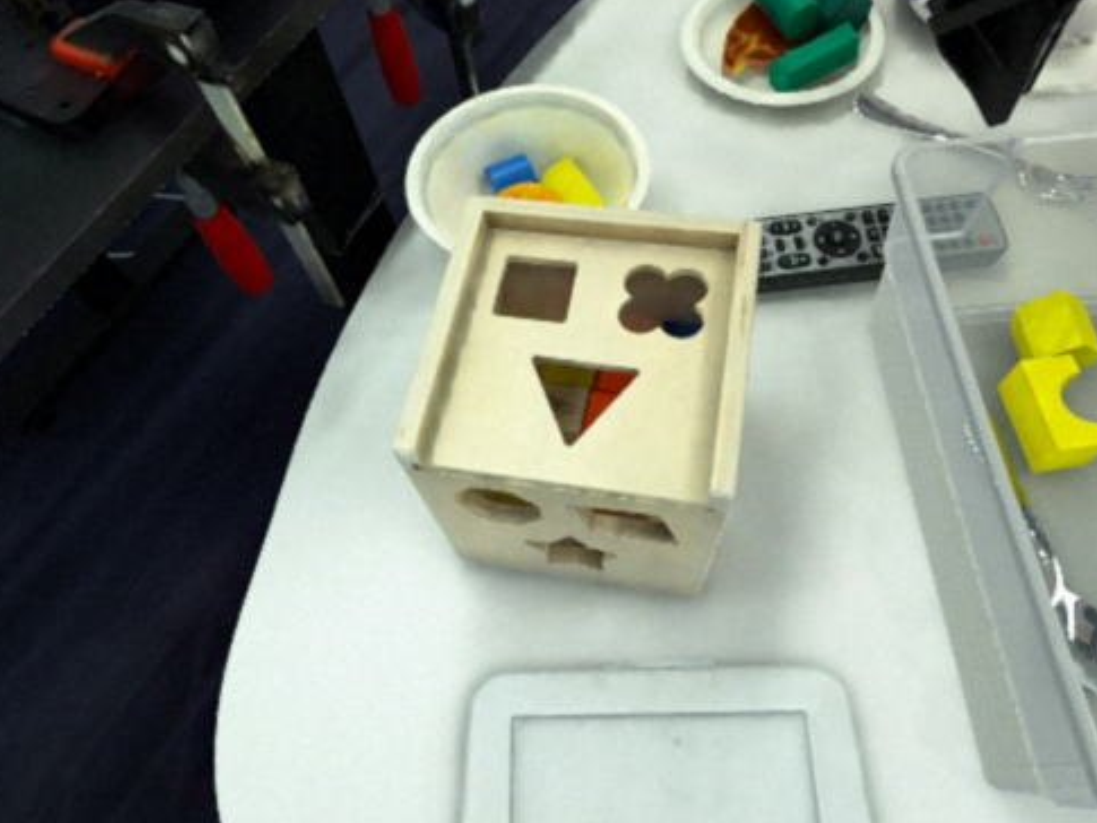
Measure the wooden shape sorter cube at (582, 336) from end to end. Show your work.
Actual span ≈ 19.1 cm
Opposite edges: (548, 574), (601, 206)
Span in the image = √((601 - 548)² + (574 - 206)²) = 372 px
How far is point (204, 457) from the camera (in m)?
1.344
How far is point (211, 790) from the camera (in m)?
1.119
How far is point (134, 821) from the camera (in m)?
1.109
